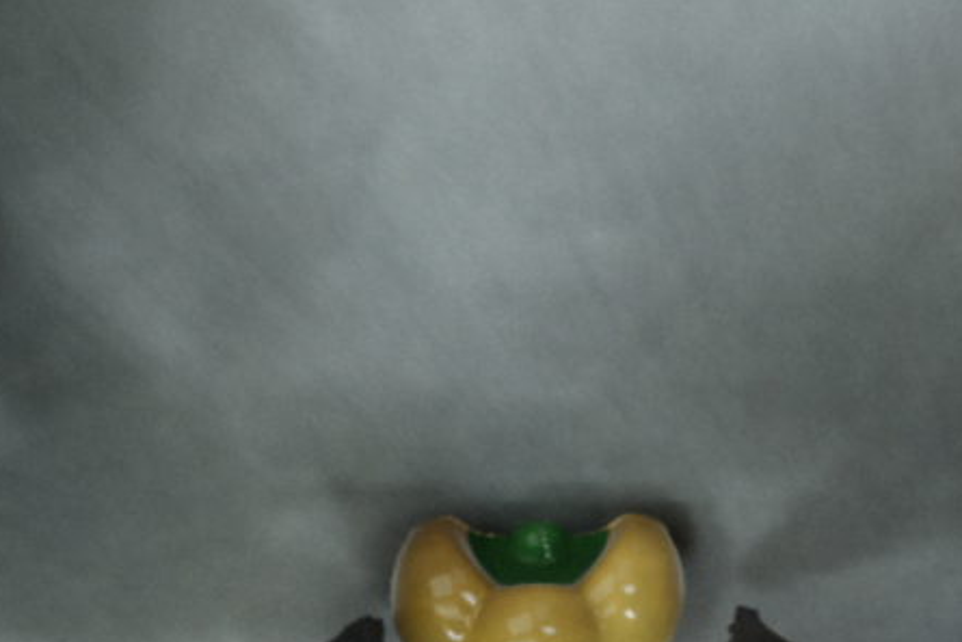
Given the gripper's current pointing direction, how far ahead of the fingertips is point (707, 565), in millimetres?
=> about 7 mm
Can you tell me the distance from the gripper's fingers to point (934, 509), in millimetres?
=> about 71 mm
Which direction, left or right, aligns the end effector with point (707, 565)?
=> right
